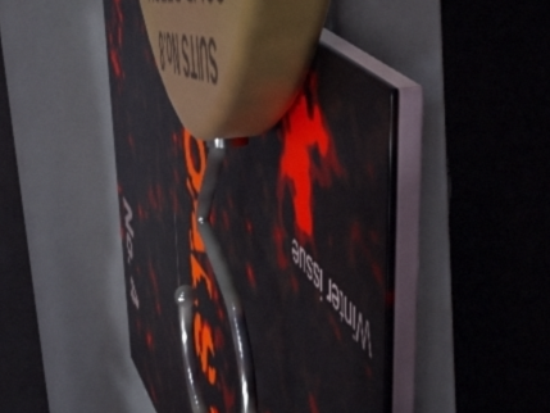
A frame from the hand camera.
What is the depth value of the wooden hanger located at 228,68 (m)?
Along the camera's viewing axis, the wooden hanger located at 228,68 is 0.164 meters out.
distance from the wooden hanger located at 228,68 to the spot at 368,135 (m)?
Measured point to point, the wooden hanger located at 228,68 and the spot at 368,135 are 0.025 meters apart.
How far away from the viewer does the spot at 349,311 sit (m)?
The spot at 349,311 lies at roughly 0.167 meters from the camera.
What's the camera-distance offset of the spot at 286,291 beyond the spot at 368,135 (m)?
Taking the spot at 368,135 as the reference, the spot at 286,291 is farther away by 0.045 meters.
Report the depth value at the spot at 319,146. [m]
The spot at 319,146 appears at a camera distance of 0.170 meters.
Hey, which is nearer the camera, the spot at 285,244 or the spot at 190,153?
The nearer to the camera, of the spot at 285,244 and the spot at 190,153, is the spot at 285,244.
